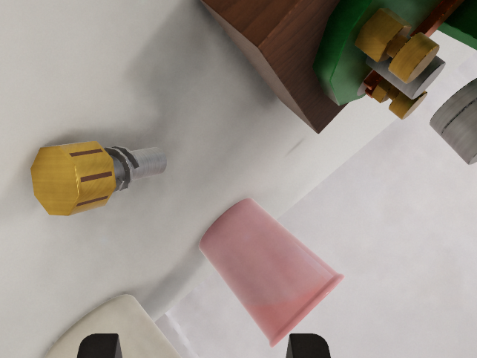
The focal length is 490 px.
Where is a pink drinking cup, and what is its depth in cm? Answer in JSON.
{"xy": [278, 280], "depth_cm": 30.6}
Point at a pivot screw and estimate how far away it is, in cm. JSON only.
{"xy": [73, 173], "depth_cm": 13.5}
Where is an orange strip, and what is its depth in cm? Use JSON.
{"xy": [430, 24], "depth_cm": 19.1}
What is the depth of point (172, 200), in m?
0.25
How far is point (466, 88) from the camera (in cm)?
15.1
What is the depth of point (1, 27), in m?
0.10
